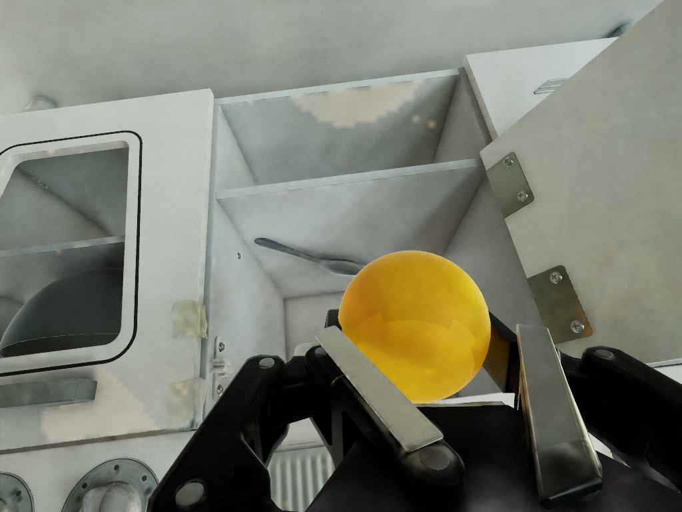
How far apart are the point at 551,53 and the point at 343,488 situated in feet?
1.31

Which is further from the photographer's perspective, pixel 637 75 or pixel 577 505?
pixel 637 75

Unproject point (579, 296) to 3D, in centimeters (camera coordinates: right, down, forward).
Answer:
(14.6, 2.5, 20.9)

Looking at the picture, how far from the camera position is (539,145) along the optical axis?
9.57 inches

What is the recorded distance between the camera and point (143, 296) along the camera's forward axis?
24.4 centimetres

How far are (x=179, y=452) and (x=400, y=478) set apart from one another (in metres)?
0.19

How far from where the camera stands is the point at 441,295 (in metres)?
0.12

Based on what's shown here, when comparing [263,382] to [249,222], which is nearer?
[263,382]

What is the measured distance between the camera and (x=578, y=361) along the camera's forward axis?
0.12 meters

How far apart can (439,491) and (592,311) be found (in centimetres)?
19.0

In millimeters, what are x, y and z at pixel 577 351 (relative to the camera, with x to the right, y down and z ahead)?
(143, 58, 206)

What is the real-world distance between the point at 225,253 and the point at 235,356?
0.292 ft

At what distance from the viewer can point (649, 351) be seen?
17.8 centimetres

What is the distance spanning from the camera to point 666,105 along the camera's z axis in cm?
18.4

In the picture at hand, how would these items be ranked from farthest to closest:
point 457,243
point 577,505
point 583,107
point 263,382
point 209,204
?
point 457,243
point 209,204
point 583,107
point 263,382
point 577,505

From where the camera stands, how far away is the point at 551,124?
237 mm

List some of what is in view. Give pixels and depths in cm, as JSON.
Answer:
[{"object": "grey spoon", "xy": [334, 264], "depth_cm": 43.8}]

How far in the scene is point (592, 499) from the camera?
0.07 m
